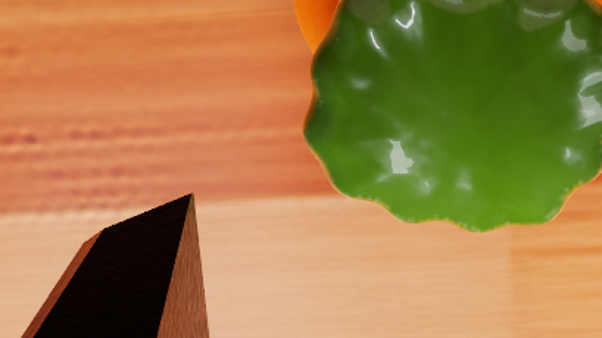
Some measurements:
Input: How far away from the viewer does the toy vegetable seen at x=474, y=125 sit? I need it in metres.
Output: 0.13 m
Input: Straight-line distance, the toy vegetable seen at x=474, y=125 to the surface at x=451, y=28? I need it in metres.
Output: 0.01 m
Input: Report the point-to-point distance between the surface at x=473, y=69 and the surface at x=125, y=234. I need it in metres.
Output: 0.04 m
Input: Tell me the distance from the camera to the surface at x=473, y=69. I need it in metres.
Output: 0.13 m
